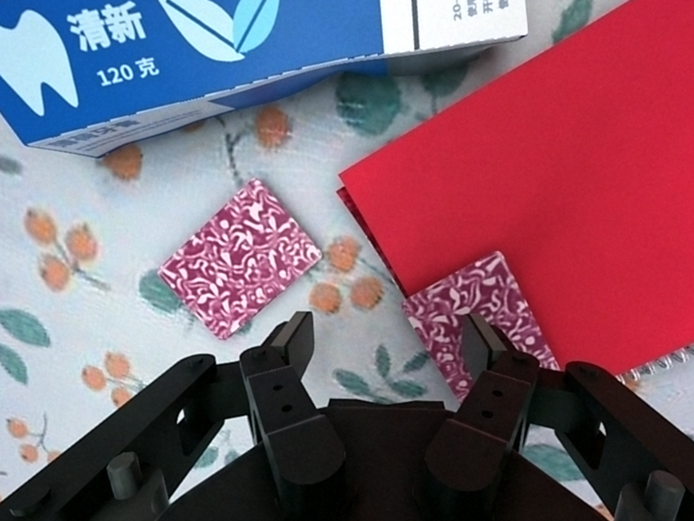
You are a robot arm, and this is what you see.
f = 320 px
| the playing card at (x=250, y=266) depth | 19.5 cm |
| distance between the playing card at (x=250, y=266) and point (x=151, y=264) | 6.6 cm |
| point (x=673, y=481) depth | 5.4 cm |
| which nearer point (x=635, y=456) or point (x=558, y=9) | point (x=635, y=456) |
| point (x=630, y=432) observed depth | 6.6 cm |
